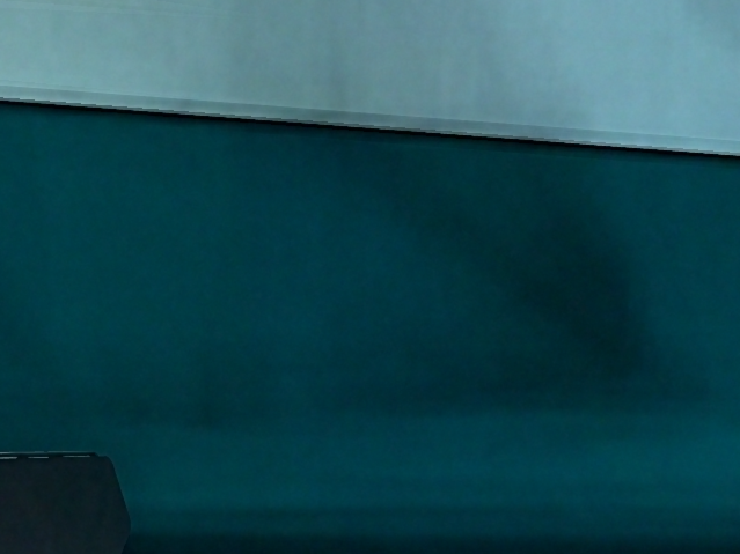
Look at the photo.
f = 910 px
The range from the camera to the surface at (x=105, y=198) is 11.5cm.
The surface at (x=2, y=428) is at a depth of 12.7cm.
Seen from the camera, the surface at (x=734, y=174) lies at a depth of 10.5cm.
